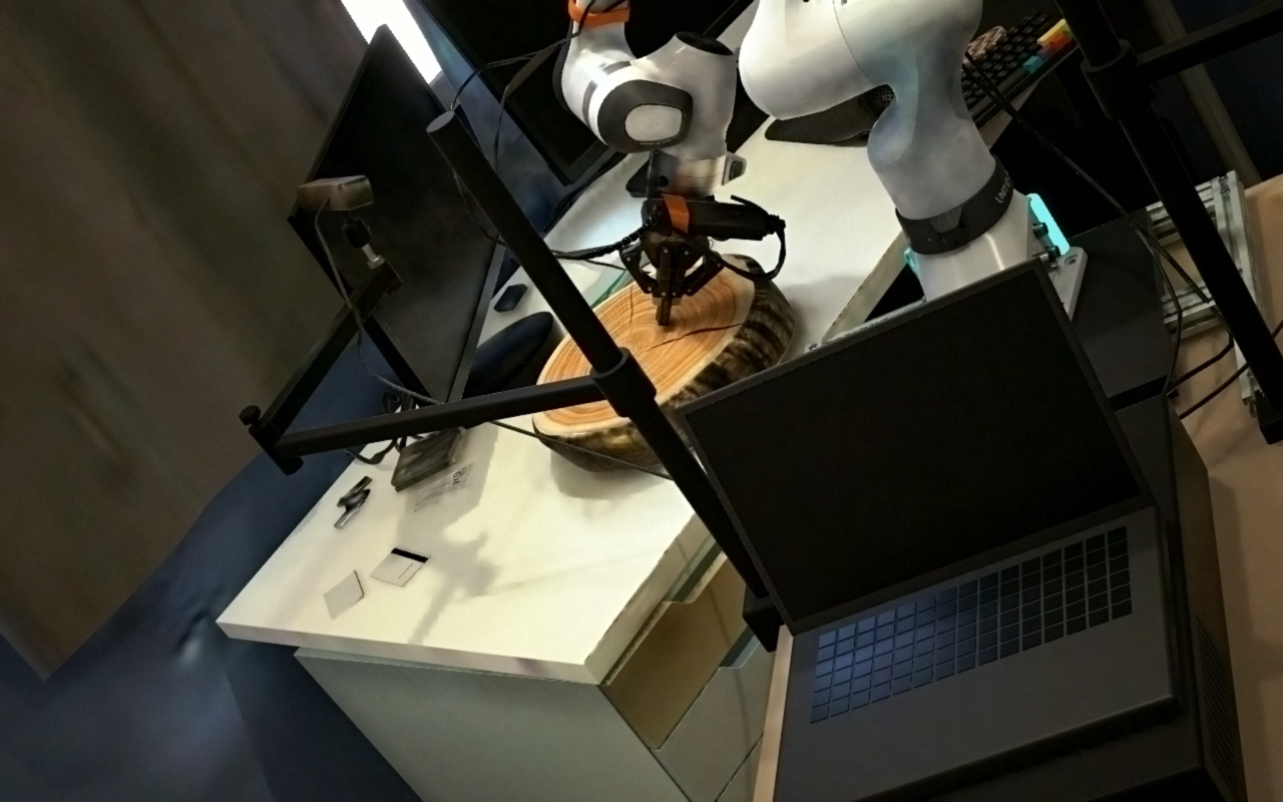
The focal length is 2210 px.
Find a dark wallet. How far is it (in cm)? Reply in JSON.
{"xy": [426, 452], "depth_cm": 290.4}
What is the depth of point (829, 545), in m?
1.890
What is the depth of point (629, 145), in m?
2.494
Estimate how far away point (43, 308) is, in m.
2.715
